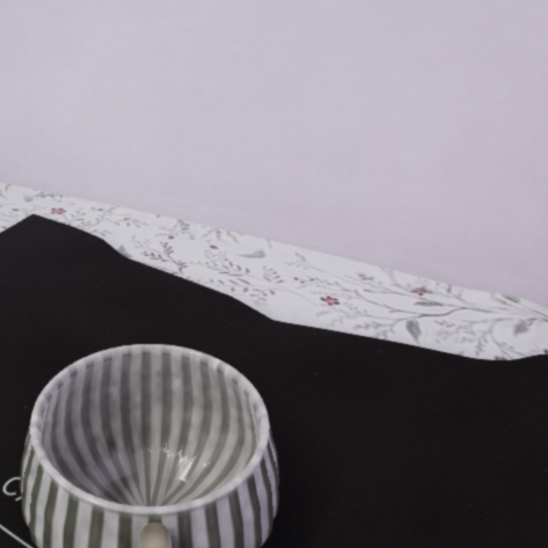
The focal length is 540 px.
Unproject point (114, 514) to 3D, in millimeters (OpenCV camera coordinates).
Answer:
(-46, 74, 148)

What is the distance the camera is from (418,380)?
339 millimetres

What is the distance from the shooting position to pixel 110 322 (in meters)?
0.354

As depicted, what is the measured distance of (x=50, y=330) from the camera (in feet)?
1.103

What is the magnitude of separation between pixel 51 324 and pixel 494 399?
0.297 meters

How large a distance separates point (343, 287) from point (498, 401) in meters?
0.165

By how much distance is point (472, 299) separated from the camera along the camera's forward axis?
0.448 metres

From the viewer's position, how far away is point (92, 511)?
14.9cm

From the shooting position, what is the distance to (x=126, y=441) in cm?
24.5

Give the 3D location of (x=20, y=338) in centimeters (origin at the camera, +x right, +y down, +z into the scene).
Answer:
(-16.4, 4.3, 32.4)

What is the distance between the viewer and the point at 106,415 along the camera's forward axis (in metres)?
0.237

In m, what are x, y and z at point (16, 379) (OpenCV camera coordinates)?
(-0.150, 0.064, 0.290)

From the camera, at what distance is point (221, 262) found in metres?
0.457

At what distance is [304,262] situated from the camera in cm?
47.4
